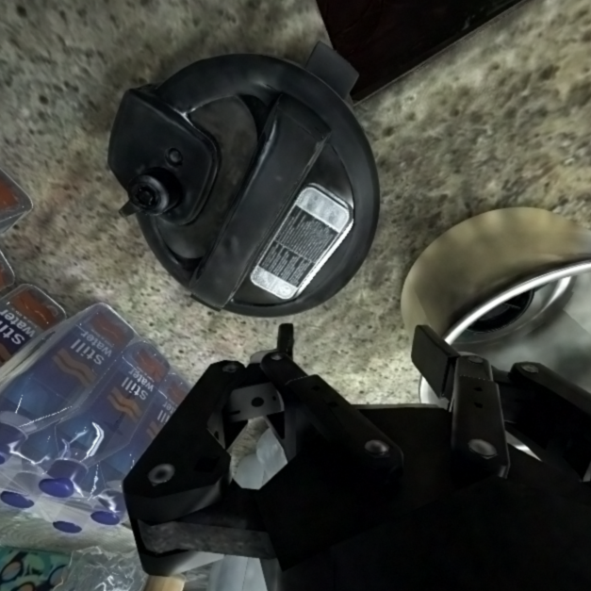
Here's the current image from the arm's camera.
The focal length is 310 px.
Is pixel (463, 425) more in the foreground than the black cooker lid at (250, 210)? Reply YES or NO. Answer: YES
how far apart the black cooker lid at (250, 210) and the water bottle at (7, 323)
Don't use digits. Answer: thirty-one centimetres
How much further from the lens than pixel (426, 564) is the water bottle at (7, 323)? Don't use digits. Answer: thirty centimetres
How far from the camera would you say pixel (299, 525) is? Don't use digits. Answer: six centimetres
For pixel (269, 164) and pixel (528, 419), how much farther from the camera is the first? Don't use digits. Answer: nine centimetres
Less than 10 centimetres from the camera: is that where pixel (52, 205) is? Reply YES or NO. Answer: NO
From the camera, how far is pixel (532, 205)? Don't use digits. Answer: twenty-nine centimetres
